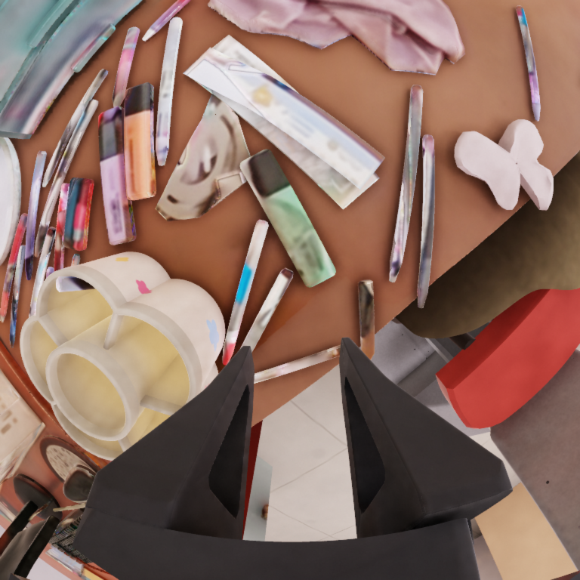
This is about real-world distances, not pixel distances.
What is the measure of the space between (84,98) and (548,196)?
1.348 ft

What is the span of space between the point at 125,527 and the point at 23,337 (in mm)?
212

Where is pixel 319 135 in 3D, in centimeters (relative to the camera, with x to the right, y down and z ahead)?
(2.1, -10.9, 19.0)

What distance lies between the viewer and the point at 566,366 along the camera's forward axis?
0.28 meters

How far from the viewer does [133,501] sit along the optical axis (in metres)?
0.04

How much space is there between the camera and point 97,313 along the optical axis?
0.21m

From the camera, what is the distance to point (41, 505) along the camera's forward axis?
0.33m

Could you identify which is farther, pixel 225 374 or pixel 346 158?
pixel 346 158

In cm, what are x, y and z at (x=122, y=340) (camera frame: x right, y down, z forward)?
(-11.0, 3.3, 17.3)

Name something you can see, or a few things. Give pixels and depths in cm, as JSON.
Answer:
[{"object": "purple highlighter", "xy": [109, 134], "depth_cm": 18.7}, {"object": "orange highlighter", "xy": [135, 145], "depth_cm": 19.0}, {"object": "grey protractor", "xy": [194, 178], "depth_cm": 20.5}]

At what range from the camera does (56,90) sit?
0.17 m

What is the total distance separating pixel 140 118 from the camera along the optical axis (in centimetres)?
18.4

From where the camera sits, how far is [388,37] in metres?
0.16

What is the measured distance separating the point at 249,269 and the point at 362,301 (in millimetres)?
87

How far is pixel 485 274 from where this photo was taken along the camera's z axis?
27.2 cm

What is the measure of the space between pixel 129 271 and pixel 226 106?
0.14 meters

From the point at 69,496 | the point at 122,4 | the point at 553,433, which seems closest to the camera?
the point at 122,4

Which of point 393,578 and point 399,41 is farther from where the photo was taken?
point 399,41
